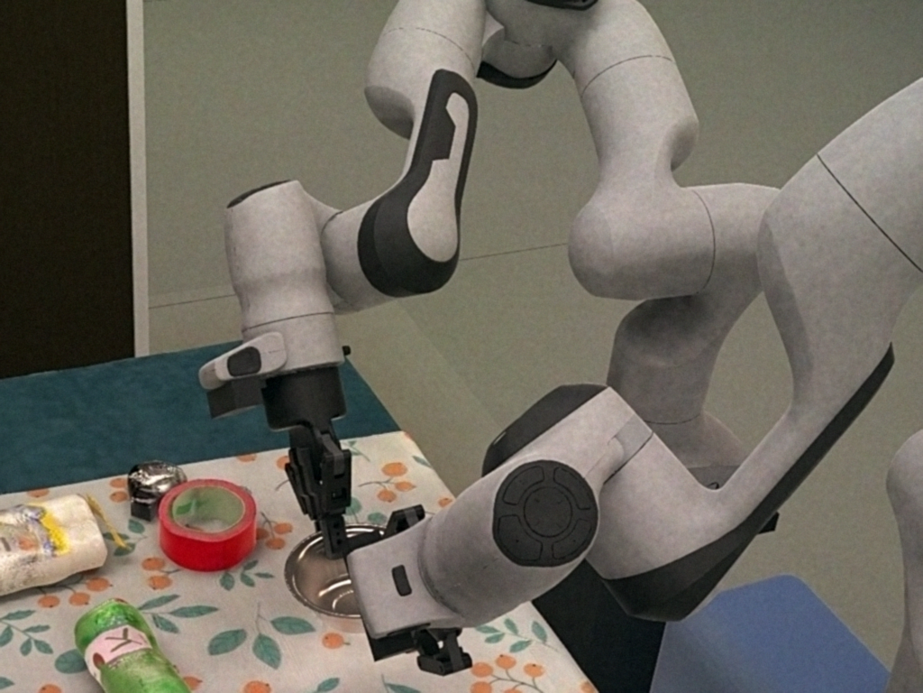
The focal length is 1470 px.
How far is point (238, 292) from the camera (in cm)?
134.7
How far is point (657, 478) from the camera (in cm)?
100.4
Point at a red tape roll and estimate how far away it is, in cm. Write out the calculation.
Position in the image: (234, 541)
Edge pixels: (159, 525), (255, 525)
Size in pixels = 255 - 159 = 96 px
Actual size ≈ 10.0 cm
Distance from the camera = focal length · actual size / size in pixels = 1470 · 10.0 / 96 = 153.1 cm
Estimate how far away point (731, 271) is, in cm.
148.3
